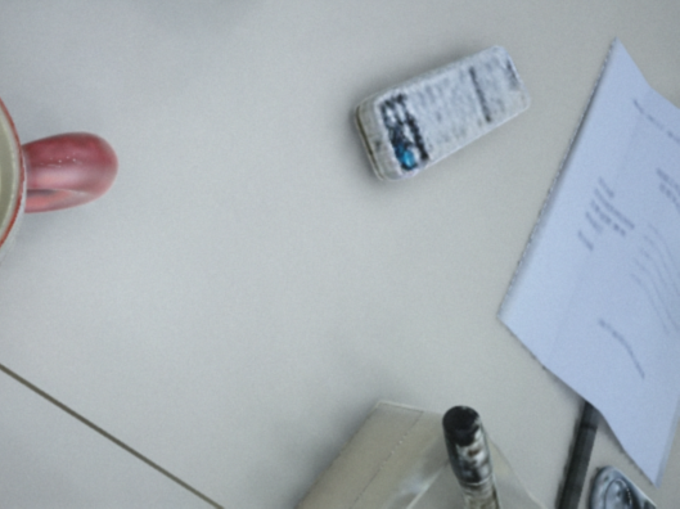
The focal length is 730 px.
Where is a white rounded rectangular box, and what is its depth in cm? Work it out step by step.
Position in the image: (396, 131)
Endpoints: (425, 73), (458, 149)
Apparent size = √((458 − 425)² + (149 − 73)²) = 83 px
Real size ≈ 5.0 cm
Distance = focal length × real size ÷ apparent size = 730 × 5.0 ÷ 83 = 44.0 cm
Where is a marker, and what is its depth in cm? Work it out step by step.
Position in the image: (472, 454)
Endpoints: (450, 464), (490, 454)
Apparent size = √((490 − 450)² + (464 − 454)²) = 41 px
Real size ≈ 1.9 cm
Distance = focal length × real size ÷ apparent size = 730 × 1.9 ÷ 41 = 33.8 cm
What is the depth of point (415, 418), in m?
0.386
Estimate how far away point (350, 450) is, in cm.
39.1
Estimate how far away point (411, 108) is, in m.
0.419
